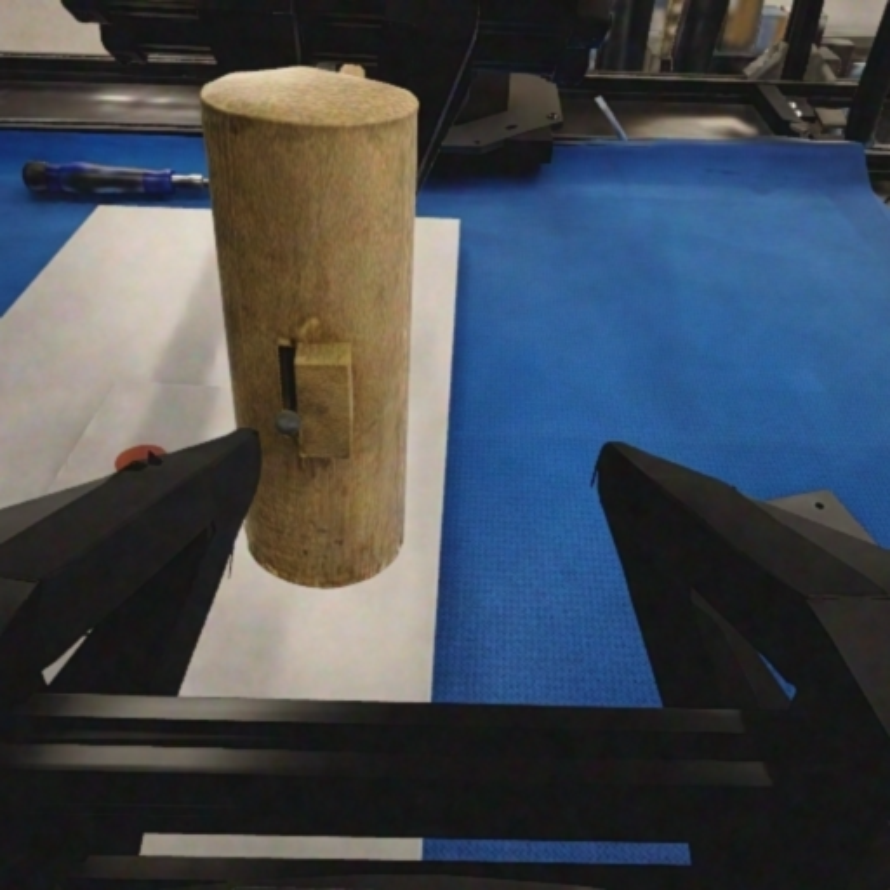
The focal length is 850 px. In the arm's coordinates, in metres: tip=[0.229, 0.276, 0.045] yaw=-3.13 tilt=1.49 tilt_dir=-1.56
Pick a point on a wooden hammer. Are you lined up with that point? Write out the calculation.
Wooden hammer: pixel (325, 350)
Where the gripper would land if it went straight down: (426, 794)
Offset right in the picture ~ -0.022 m
Offset up in the picture ~ 0.023 m
Picture right, in the arm's axes = (cos(yaw), sin(yaw)) = (cos(-3.13), sin(-3.13)) = (-1.000, -0.012)
Picture up, in the arm's axes = (-sin(yaw), cos(yaw)) = (0.012, -1.000)
Move = offset right * picture right + offset up * picture up = -0.022 * (-1.000, -0.012) + 0.023 * (0.012, -1.000) = (0.022, -0.023) m
New position = tip + move = (0.229, 0.276) + (0.022, -0.023) = (0.251, 0.253) m
Distance to move = sqrt(0.022**2 + (-0.023)**2) = 0.032 m
Lined up (within 0.02 m)? 0.032 >= 0.02, so no
